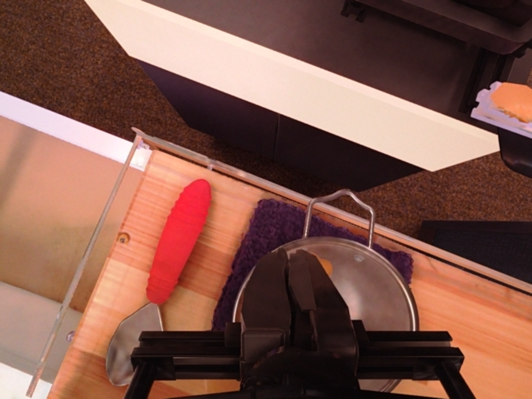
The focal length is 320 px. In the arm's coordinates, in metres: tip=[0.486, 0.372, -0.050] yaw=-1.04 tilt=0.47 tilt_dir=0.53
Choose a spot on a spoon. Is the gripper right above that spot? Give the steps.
Spoon: at (171, 247)
Going straight down, the gripper lands at: (282, 260)
Gap right in the picture ≈ -0.067 m
Gap up in the picture ≈ 0.007 m
Picture right, in the arm's axes = (cos(yaw), sin(yaw)) = (cos(-1.04), sin(-1.04)) = (0.506, -0.862)
Picture up, in the arm's axes = (-sin(yaw), cos(yaw)) = (0.862, 0.506)
Move = gap right · picture right + gap up · picture up = -0.067 · (0.506, -0.862) + 0.007 · (0.862, 0.506) = (-0.028, 0.061) m
Goal = tip + move = (0.486, 0.372) + (-0.028, 0.061) = (0.458, 0.433) m
Distance to move = √((-0.028)² + 0.061²) = 0.067 m
Lined up (within 0.02 m)? 0.067 ≥ 0.02, so no
